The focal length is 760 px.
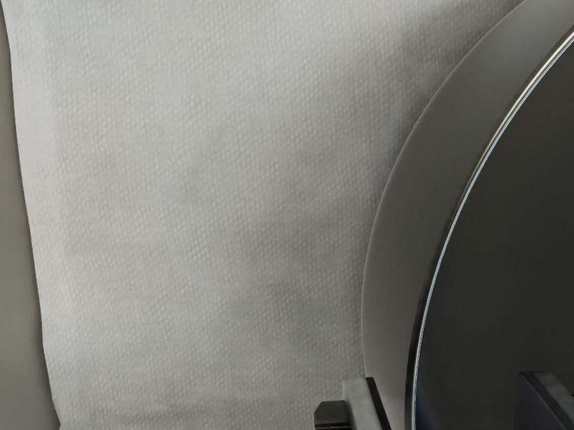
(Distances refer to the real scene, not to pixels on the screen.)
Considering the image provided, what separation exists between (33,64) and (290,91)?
0.284ft

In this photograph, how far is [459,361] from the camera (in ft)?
0.917

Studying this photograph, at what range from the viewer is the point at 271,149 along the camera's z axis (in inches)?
10.44

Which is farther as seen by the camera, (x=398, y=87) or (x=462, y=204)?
(x=398, y=87)

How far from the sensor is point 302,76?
26.2 cm

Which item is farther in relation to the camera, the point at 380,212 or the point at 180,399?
the point at 180,399

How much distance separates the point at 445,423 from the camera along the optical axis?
28.3 cm

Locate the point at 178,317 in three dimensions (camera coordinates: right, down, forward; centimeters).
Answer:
(-3.9, 3.7, 27.3)

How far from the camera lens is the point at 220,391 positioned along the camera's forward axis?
0.278 m

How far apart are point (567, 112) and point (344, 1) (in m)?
0.086

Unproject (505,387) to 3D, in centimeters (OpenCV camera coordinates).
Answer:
(8.1, 6.4, 28.2)

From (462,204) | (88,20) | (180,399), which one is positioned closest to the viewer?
(462,204)

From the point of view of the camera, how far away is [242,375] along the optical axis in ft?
0.912

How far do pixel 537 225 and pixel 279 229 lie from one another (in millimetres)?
92

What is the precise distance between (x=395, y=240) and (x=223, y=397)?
0.109 m

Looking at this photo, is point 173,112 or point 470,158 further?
point 173,112

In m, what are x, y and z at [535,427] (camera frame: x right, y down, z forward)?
(0.050, 0.042, 0.151)

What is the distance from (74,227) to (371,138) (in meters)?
0.108

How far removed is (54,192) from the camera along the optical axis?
264mm

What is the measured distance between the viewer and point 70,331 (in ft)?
0.889

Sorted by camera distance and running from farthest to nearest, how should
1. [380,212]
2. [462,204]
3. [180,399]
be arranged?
1. [180,399]
2. [380,212]
3. [462,204]

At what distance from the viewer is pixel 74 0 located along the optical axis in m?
0.254
